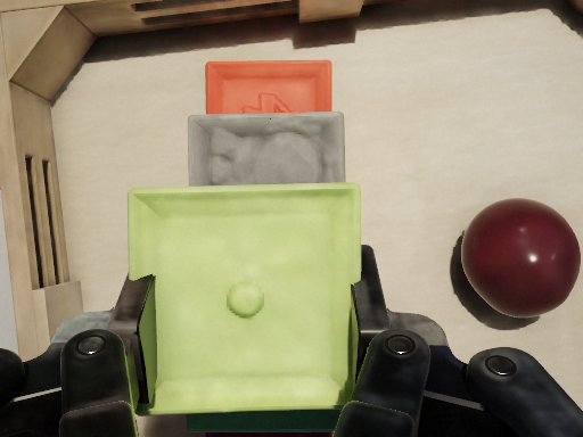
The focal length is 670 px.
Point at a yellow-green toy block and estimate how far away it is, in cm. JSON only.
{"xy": [235, 302], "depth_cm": 15.5}
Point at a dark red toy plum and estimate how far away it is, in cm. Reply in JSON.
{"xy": [503, 261], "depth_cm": 28.6}
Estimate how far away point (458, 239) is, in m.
0.33
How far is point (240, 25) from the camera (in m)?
0.33
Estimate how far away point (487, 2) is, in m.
0.33
